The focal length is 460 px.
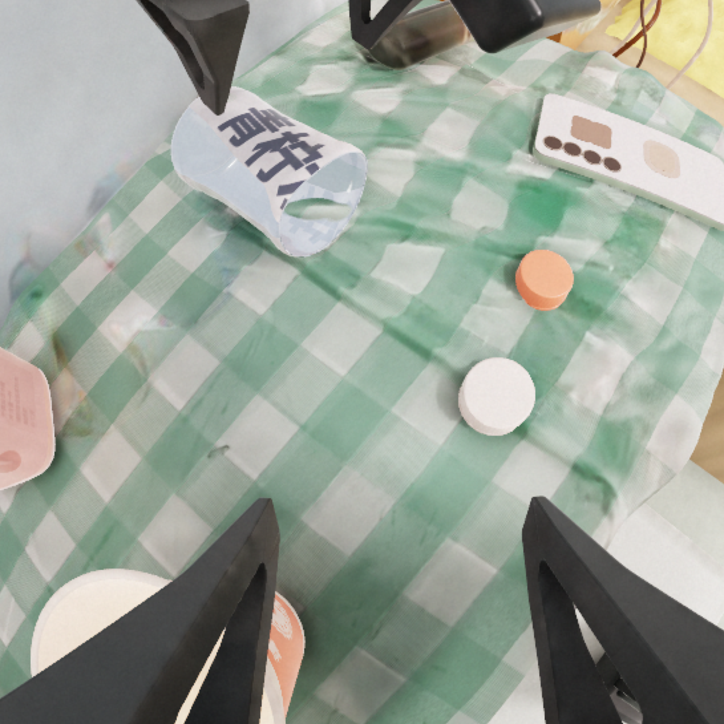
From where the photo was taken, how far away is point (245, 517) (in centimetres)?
9.0

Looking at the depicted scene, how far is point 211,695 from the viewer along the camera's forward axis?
0.075 m

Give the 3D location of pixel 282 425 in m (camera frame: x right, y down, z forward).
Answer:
(-0.042, 0.033, 0.239)

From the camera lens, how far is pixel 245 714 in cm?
7.3

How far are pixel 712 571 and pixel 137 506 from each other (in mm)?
833

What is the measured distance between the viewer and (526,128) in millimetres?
294

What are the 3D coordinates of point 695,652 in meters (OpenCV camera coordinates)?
(0.044, 0.039, 0.041)

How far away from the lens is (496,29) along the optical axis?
0.090 metres

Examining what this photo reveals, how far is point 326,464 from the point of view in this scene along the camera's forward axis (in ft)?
0.757

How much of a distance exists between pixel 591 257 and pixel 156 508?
0.294 meters

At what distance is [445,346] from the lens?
0.236m

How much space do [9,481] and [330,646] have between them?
210 millimetres

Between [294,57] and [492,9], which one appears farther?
[294,57]

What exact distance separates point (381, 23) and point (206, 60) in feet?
0.361

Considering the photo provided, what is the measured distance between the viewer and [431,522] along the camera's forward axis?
0.216 metres

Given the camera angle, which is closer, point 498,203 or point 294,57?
point 498,203

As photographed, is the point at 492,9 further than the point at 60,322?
No
